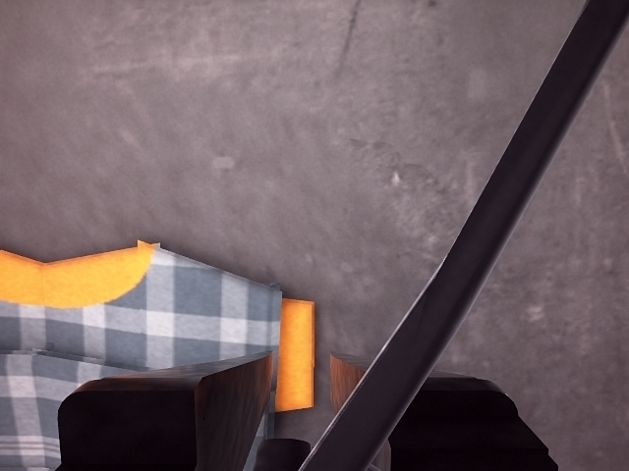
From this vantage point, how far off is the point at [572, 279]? 0.195 m
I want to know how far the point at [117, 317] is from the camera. 0.203 m
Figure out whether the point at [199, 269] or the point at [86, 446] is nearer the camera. the point at [86, 446]
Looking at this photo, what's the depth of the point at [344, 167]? 0.191 m
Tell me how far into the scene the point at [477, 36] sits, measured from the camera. 0.176 m
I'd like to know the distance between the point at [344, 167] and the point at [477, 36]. 0.088 m
